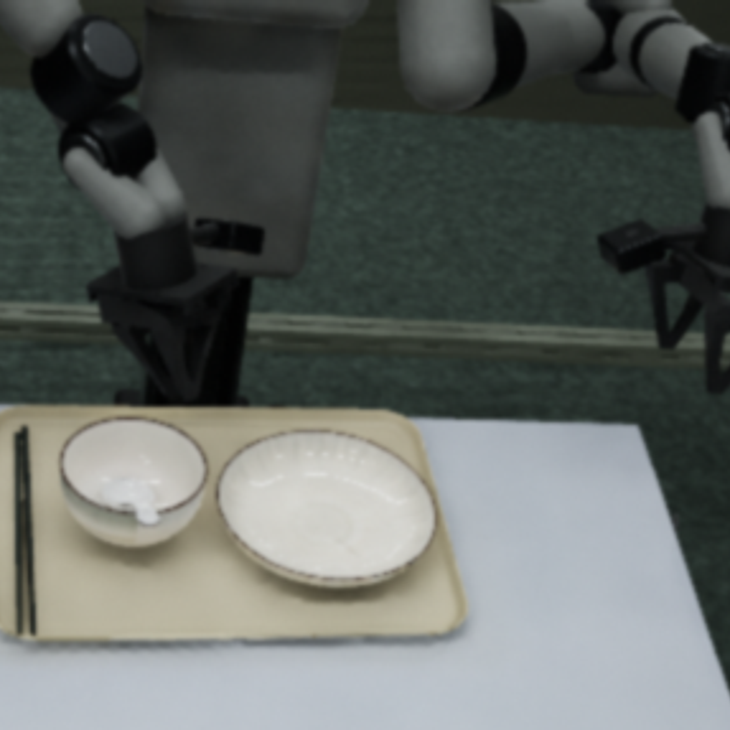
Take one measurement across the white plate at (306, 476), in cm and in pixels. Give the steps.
Physical size: about 18.0 cm
Opposite edges: (219, 508), (437, 508)
Size in the image = 437 - 219 = 218 px
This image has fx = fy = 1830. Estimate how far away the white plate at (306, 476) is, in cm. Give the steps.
Depth = focal length * physical size / size in the image = 1830 * 18.0 / 218 = 151.1 cm
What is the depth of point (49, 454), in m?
1.538
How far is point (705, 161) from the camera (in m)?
1.472
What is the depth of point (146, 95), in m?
1.613
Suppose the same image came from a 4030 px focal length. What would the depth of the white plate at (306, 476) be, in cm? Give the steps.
Depth = focal length * physical size / size in the image = 4030 * 18.0 / 218 = 332.8 cm
